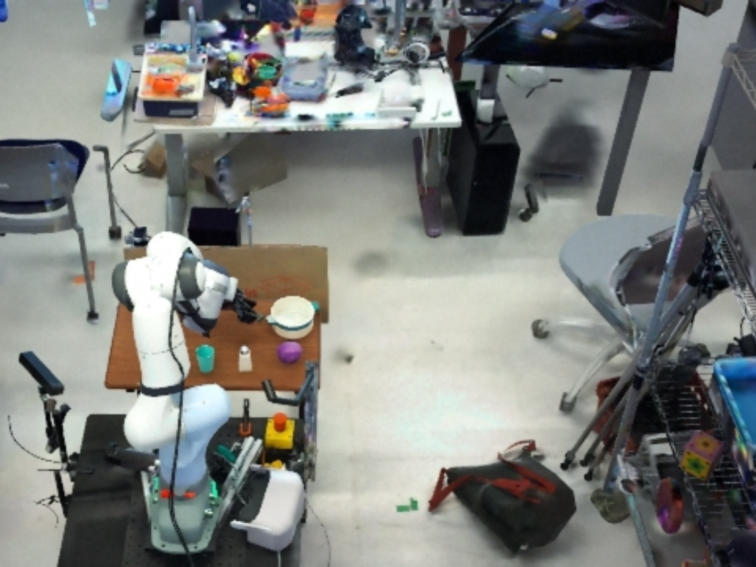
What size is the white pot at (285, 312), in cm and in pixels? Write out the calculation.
Actual size ≈ 13.3 cm
Opposite edges: (271, 309), (313, 325)
Size in the image = √((313 − 271)² + (325 − 309)²) = 45 px
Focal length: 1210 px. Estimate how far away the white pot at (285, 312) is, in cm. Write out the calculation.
Depth = focal length × actual size / size in the image = 1210 × 13.3 / 45 = 357.6 cm
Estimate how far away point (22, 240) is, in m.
4.949
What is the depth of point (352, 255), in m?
4.878
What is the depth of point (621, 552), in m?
3.874
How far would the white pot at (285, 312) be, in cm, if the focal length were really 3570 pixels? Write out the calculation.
Depth = focal length × actual size / size in the image = 3570 × 13.3 / 45 = 1055.1 cm
